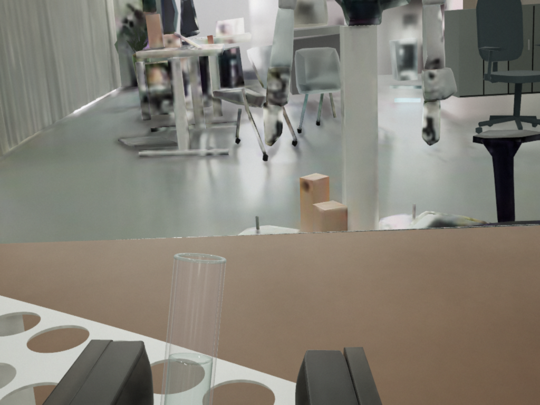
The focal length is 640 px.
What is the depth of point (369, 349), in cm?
42.8
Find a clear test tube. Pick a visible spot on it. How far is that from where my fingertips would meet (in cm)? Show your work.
Where the fingertips would meet: at (227, 374), depth ~ 17.2 cm
Clear test tube: at (196, 381), depth ~ 17.5 cm
Ahead = object depth - fingertip depth = 17.5 - 17.2 = 0.3 cm
Right of the fingertips ~ -0.9 cm
Down from the fingertips ~ 0.3 cm
Total distance = sqrt(ahead**2 + right**2 + down**2) = sqrt(0.3**2 + (-0.9)**2 + 0.3**2) = 1.0 cm
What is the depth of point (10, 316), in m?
0.28
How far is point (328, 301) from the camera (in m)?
0.50
